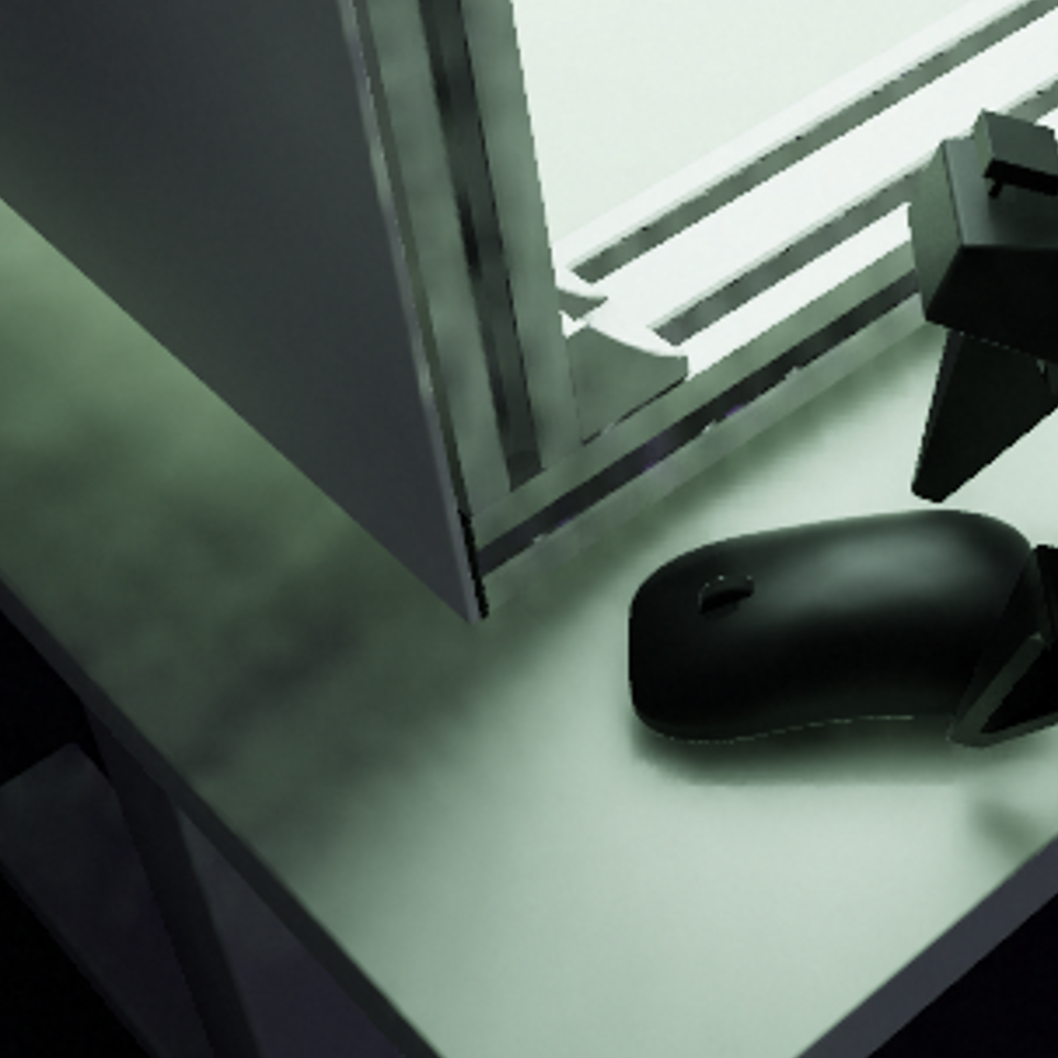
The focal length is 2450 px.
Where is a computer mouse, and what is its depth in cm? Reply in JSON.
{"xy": [794, 588], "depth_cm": 66.1}
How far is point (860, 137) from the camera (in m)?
0.803
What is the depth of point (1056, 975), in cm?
145.9
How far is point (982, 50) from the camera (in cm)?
85.8
